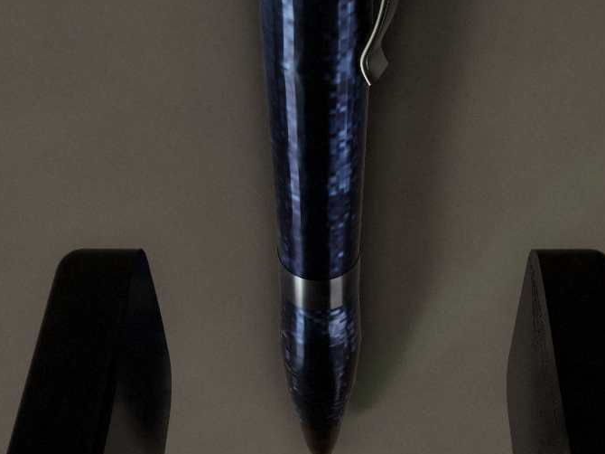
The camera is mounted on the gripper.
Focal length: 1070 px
What's the camera's distance to the spot at pixel <255, 89>? -> 0.125 meters.
Estimate the camera's range to the spot at pixel <580, 447>. -> 0.075 meters.
Work out how far the spot at pixel <142, 414> is from the camera's viewpoint. -> 0.090 meters.
What's the range from the camera to the spot at pixel <33, 355>? -> 0.083 meters.
If I'm looking through this camera, how far away is the spot at pixel <185, 375>? -> 0.168 meters.
Of the spot at pixel <561, 270> and the spot at pixel <308, 166>, which sits deeper in the scene? -> The spot at pixel <308, 166>.
how far between the spot at pixel <308, 166> and the spot at pixel <580, 447> -> 0.053 meters.
